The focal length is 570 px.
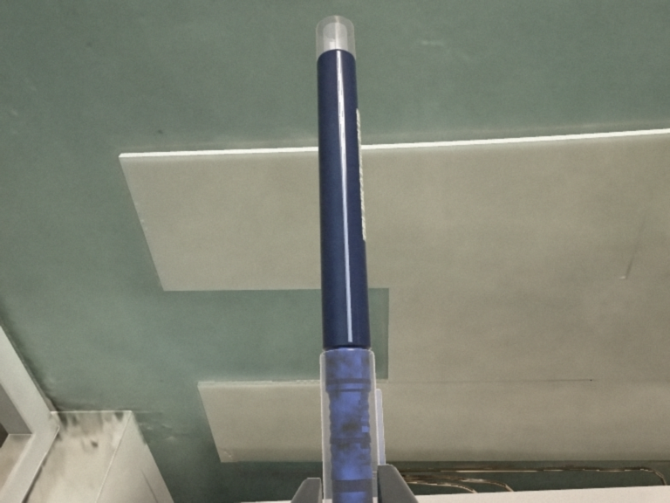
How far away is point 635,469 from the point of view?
47.8cm

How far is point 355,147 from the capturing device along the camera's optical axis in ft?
0.42

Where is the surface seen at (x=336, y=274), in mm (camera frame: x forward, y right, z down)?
(117, 0, 5)

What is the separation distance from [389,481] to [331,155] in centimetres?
6.9

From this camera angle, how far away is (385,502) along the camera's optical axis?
88mm

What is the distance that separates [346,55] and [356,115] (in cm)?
1.6

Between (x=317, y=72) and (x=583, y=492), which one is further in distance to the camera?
(x=583, y=492)

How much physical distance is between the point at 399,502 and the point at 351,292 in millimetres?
42

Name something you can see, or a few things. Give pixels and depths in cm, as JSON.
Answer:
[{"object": "blue pen", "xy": [334, 67], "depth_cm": 13.4}]

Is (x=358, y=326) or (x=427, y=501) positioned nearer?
(x=358, y=326)

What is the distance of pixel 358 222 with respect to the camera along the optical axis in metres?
0.12

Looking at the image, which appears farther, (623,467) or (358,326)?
(623,467)

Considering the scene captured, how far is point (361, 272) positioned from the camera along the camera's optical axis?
0.390ft

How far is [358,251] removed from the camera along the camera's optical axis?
0.12 m

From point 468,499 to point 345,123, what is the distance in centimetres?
41.6

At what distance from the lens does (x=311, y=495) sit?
0.320 feet

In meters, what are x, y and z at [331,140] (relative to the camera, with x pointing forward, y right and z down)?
(0.128, -0.001, -0.025)

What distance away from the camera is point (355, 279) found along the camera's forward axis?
11.7cm
